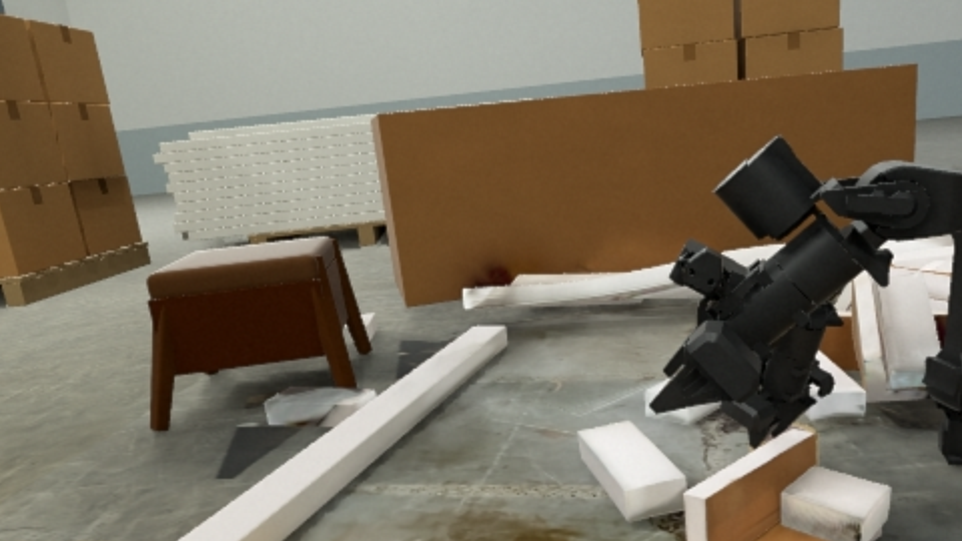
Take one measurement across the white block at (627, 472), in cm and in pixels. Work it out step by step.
Actual size ≈ 9.8 cm
Edge pixels: (605, 490), (659, 449)
Size in pixels = √((659 - 605)² + (490 - 449)²) = 68 px
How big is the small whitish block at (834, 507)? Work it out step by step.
Actual size ≈ 12.1 cm
Edge pixels: (781, 492), (885, 522)
Size in pixels = √((885 - 781)² + (522 - 492)²) = 108 px
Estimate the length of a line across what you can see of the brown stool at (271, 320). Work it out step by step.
Actual size ≈ 48.9 cm
Edge pixels: (152, 347), (356, 301)
Size in pixels = √((356 - 152)² + (347 - 301)²) = 209 px
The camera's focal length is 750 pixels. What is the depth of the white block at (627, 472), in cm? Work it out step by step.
Depth = focal length · actual size / size in pixels = 750 · 9.8 / 68 = 108.1 cm
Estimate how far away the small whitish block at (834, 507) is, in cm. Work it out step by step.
Depth = focal length · actual size / size in pixels = 750 · 12.1 / 108 = 84.0 cm
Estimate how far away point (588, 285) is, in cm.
190.7
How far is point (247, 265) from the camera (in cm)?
148.8
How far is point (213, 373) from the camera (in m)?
1.866
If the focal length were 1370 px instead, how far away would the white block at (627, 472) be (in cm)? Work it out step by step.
Depth = focal length · actual size / size in pixels = 1370 · 9.8 / 68 = 197.4 cm
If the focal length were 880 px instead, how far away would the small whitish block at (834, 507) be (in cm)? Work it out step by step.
Depth = focal length · actual size / size in pixels = 880 · 12.1 / 108 = 98.6 cm
